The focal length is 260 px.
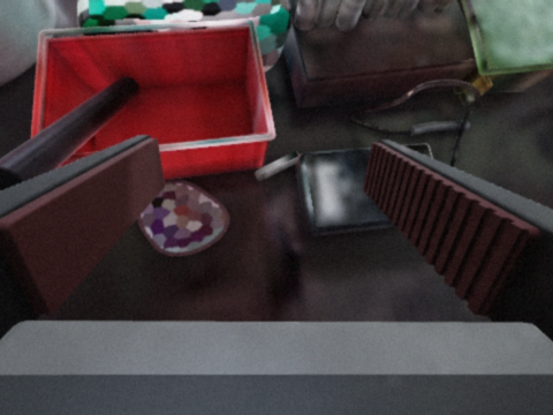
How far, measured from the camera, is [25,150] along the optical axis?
11.4 centimetres

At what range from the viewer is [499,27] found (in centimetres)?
22.0

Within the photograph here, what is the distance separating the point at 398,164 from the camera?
0.291 feet

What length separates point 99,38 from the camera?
0.167 m

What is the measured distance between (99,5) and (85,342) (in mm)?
237

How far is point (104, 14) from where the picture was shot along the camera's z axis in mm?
171

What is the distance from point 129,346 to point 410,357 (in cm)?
2.5

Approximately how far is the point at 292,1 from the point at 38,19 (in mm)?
208

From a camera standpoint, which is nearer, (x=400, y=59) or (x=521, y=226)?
(x=521, y=226)

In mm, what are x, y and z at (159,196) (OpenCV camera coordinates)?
(-90, -9, 194)

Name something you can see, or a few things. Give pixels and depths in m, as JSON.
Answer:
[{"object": "purple sticker", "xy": [191, 226], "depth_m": 0.191}, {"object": "grey memory stick", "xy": [279, 165], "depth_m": 0.204}, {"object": "dark cable", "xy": [459, 125], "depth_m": 0.237}, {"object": "black stick", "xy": [93, 111], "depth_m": 0.155}]

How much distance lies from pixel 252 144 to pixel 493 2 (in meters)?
0.242

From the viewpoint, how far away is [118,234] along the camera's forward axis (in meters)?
0.074

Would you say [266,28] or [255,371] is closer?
[255,371]

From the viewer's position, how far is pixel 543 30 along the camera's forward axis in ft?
0.738

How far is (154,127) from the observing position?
0.207 metres

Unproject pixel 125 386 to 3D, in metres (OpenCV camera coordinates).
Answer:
(-0.012, 0.014, 0.019)

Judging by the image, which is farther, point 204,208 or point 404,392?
point 204,208
